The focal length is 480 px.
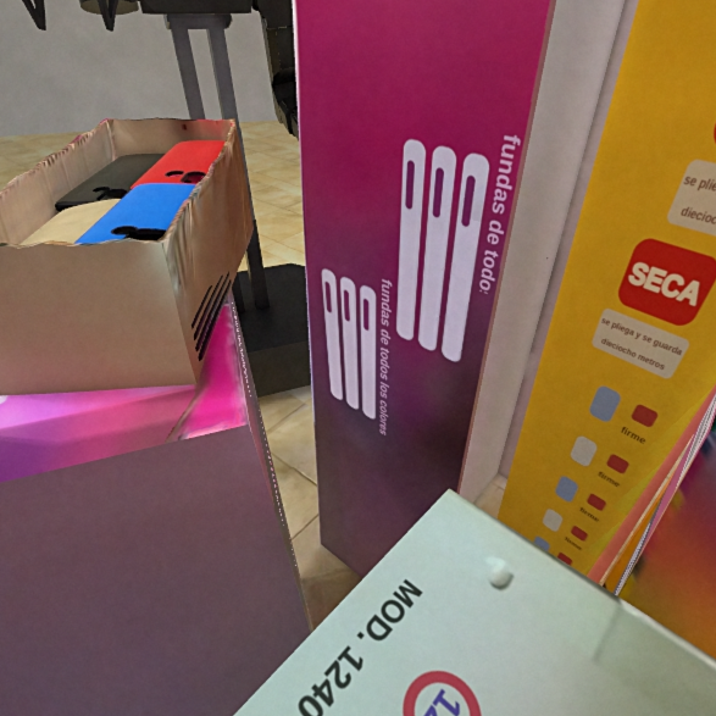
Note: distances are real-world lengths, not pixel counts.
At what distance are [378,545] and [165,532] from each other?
0.77 meters

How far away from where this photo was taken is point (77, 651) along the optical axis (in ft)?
1.69

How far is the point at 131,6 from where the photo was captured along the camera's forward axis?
3.985 ft

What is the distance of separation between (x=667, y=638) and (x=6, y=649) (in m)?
0.60

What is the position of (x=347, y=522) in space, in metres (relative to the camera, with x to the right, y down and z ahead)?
(-0.025, 0.410, 1.175)

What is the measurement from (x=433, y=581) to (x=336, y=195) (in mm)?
500

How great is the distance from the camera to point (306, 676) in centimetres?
33.6

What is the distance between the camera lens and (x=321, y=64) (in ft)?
1.91

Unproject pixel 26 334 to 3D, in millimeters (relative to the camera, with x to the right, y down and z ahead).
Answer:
(-262, -17, 396)

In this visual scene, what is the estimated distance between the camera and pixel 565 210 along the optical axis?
1.00 metres

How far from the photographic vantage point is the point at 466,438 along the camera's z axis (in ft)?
2.38

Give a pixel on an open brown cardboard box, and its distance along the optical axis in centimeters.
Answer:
(7, 299), 37.7 centimeters

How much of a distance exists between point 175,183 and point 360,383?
17.61 inches

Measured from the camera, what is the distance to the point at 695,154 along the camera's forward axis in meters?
0.40

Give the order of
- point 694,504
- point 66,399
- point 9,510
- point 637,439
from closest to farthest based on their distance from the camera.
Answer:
1. point 694,504
2. point 9,510
3. point 66,399
4. point 637,439

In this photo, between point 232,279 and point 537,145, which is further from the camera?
point 537,145

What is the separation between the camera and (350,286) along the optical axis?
0.74 metres

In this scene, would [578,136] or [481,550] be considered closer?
[481,550]
